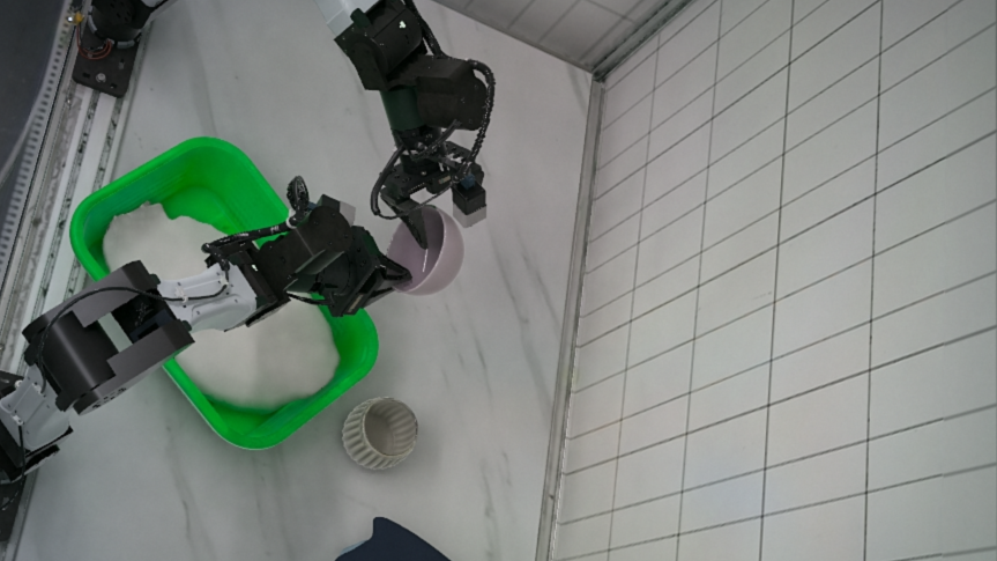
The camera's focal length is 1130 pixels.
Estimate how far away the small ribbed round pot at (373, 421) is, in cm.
151.7
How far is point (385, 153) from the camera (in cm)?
169.2
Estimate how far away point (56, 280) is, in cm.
142.5
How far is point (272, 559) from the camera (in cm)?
148.1
